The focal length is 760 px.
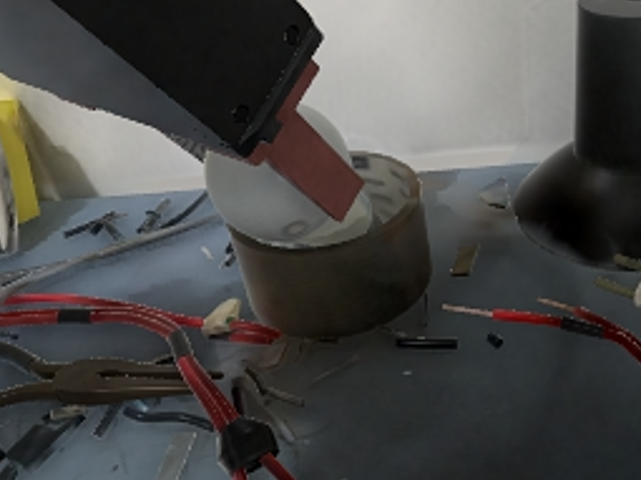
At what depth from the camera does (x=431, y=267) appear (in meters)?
0.350

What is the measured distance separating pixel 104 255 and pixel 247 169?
14.9cm

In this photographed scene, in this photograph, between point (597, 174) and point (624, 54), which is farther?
point (597, 174)

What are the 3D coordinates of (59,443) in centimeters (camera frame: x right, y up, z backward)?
(-9.4, -7.5, -31.2)

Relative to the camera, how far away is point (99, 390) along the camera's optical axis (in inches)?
12.46

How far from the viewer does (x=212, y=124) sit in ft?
0.667

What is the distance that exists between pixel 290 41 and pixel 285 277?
4.90 inches

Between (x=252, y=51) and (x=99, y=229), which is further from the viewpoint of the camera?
(x=99, y=229)

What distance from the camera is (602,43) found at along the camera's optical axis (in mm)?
303

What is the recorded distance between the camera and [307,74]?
23.5 cm

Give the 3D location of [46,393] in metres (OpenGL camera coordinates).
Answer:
(-0.104, -0.059, -0.326)

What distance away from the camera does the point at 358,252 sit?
30.6cm

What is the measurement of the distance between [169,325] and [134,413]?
40 mm

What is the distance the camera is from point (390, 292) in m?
0.323

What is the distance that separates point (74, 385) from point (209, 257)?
98 mm

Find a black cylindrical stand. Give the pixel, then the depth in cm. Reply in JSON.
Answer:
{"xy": [594, 202], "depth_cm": 33.3}

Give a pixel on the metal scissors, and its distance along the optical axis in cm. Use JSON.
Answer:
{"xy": [116, 247], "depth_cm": 41.6}

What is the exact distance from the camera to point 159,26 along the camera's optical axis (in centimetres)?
18.5
